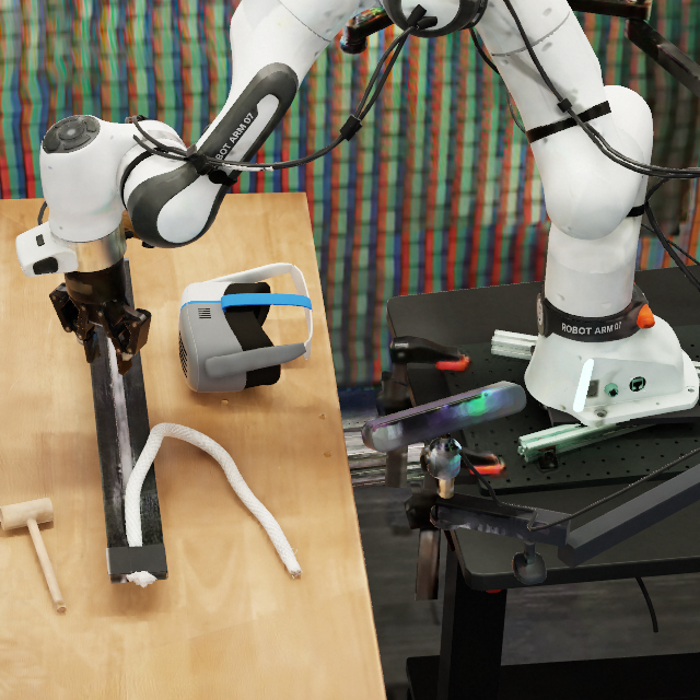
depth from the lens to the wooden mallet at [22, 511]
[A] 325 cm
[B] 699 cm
A

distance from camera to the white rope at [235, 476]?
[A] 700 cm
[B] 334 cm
B

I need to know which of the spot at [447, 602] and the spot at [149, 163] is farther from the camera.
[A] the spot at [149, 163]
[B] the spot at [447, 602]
B

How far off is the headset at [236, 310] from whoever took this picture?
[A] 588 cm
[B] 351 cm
B

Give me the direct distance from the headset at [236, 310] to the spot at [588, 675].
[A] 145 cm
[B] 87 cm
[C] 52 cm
B

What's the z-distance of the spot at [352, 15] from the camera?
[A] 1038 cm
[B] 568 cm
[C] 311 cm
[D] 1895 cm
C

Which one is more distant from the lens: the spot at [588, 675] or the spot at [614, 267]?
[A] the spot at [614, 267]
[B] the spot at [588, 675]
B

